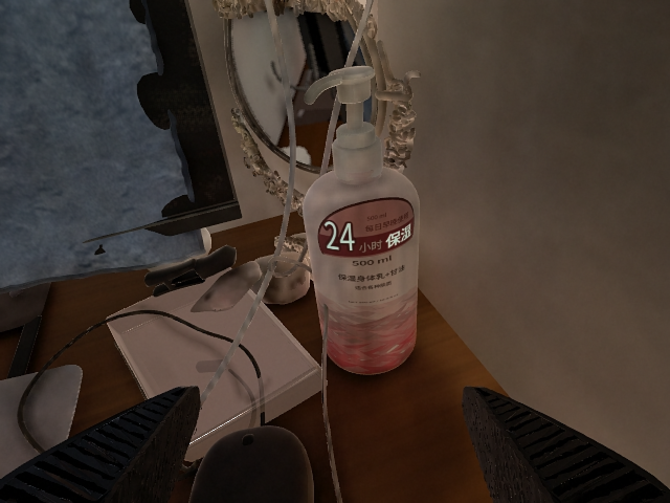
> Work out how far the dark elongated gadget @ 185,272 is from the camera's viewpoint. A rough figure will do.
About 12 inches from the camera.
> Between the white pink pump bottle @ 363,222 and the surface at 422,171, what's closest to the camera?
It's the white pink pump bottle @ 363,222.
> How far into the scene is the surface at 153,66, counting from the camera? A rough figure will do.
Roughly 9 inches.
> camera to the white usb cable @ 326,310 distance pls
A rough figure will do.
The camera is 10 inches from the white usb cable @ 326,310.
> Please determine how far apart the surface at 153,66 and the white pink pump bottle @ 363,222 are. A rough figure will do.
Just about 6 inches.
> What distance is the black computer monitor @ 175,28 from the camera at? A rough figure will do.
Maybe 9 inches.
